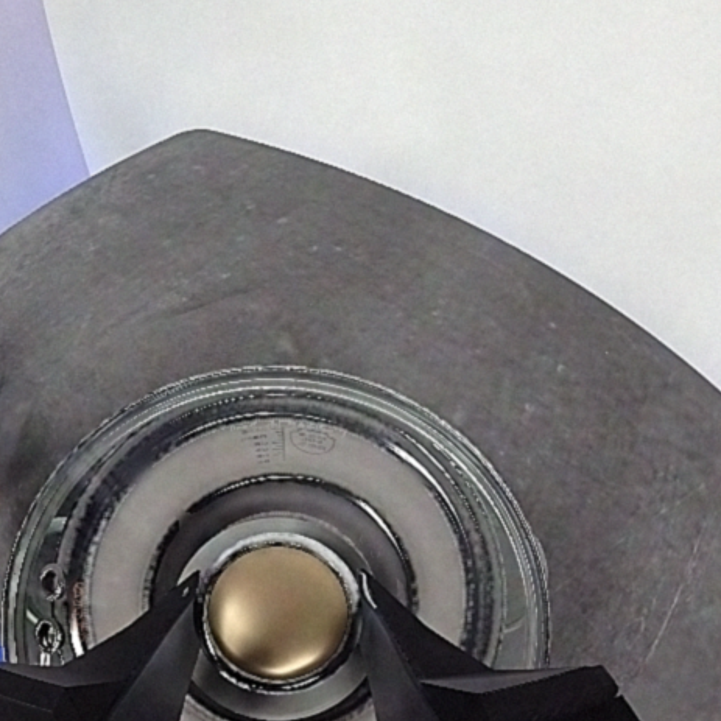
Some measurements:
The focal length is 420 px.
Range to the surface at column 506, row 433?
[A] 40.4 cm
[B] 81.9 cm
[A] 40.4 cm

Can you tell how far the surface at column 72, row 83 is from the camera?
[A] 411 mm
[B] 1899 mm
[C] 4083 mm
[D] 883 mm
[D] 883 mm

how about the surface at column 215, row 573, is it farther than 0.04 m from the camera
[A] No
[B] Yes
[B] Yes

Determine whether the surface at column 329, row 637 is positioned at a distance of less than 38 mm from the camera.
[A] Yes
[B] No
[B] No

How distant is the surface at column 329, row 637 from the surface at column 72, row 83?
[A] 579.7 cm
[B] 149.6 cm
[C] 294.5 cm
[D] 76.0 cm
[B] 149.6 cm

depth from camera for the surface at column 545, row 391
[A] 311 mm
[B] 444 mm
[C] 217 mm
[B] 444 mm

